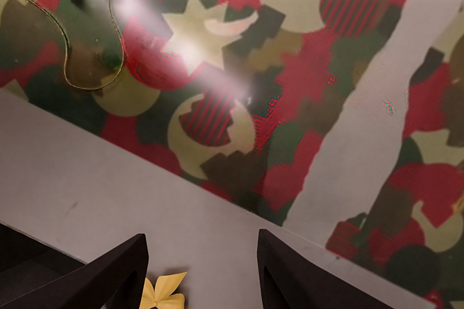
distance gripper fingertips→the yellow bow at pixel (151, 301) (centimeters)? 9 cm
distance gripper fingertips→the surface at (365, 33) (centimeters)? 17 cm
distance gripper fingertips→the surface at (39, 238) (centimeters)? 13 cm
